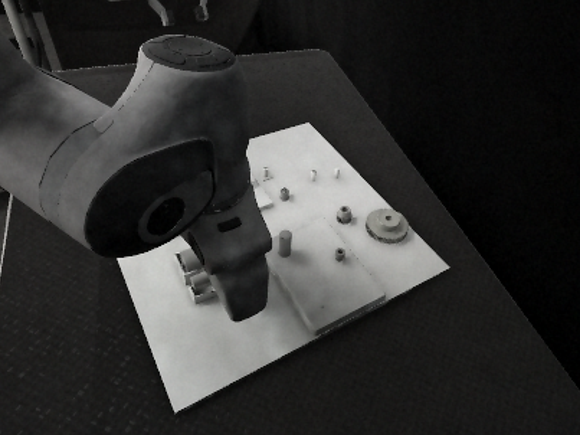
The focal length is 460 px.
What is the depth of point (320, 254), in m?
0.62
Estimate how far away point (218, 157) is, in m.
0.38
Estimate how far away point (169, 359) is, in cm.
50.7
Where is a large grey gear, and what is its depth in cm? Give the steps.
Position in the image: (380, 226)
Endpoints: (367, 219), (407, 233)
Size in the image = √((407 − 367)² + (233 − 219)²) = 42 px
True size ≈ 6.0 cm
Distance from the camera = focal length × true size / size in the image = 460 × 6.0 / 42 = 65.7 cm
